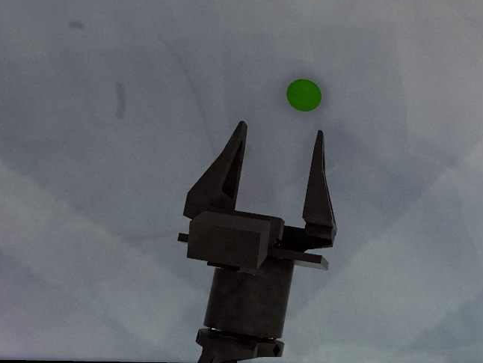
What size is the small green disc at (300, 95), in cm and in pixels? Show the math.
Actual span ≈ 3.0 cm
Edges: (286, 95), (321, 95)
Apparent span = 321 − 286 = 35 px
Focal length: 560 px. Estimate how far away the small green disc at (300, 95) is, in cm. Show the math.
Depth = focal length × actual span / apparent span = 560 × 3.0 / 35 = 48.0 cm
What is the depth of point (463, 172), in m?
0.50
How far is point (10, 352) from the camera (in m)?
0.78
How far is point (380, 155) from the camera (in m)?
0.51
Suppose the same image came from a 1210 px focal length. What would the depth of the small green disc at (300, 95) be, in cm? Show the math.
Depth = focal length × actual span / apparent span = 1210 × 3.0 / 35 = 103.7 cm
